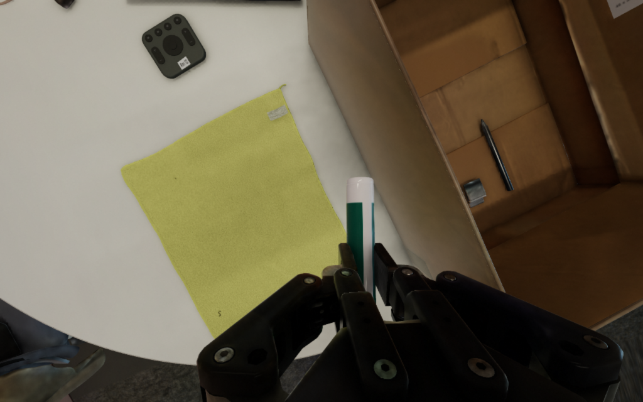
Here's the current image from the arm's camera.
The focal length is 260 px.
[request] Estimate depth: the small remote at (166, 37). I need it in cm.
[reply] Its depth is about 43.4 cm.
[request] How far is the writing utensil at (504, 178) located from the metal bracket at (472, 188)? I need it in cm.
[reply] approx 6.6 cm
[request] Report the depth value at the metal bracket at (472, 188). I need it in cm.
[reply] That's 46.8 cm.
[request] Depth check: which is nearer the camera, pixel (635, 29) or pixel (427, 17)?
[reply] That would be pixel (635, 29).
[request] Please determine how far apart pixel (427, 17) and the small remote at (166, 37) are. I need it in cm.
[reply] About 45.1 cm apart.
